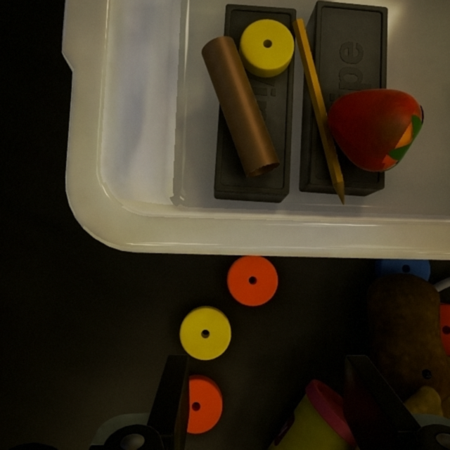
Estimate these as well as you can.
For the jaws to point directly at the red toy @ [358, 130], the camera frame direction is up.
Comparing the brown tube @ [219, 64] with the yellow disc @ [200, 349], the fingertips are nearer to the yellow disc.
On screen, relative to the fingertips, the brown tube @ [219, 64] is higher.
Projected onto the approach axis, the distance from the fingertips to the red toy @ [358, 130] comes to 94 mm.
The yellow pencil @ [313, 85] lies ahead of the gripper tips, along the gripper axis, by 129 mm.
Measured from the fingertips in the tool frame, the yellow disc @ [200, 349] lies 29 mm to the left, 46 mm down and 114 mm forward.
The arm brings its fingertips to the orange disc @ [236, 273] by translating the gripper 6 mm to the left, 2 mm up and 126 mm forward.
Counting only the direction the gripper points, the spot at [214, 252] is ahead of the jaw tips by 44 mm.
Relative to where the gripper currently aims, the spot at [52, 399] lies 129 mm to the left and 82 mm down.
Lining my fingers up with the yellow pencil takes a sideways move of 42 mm to the right.
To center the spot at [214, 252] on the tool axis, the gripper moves 18 mm to the left and 34 mm up.
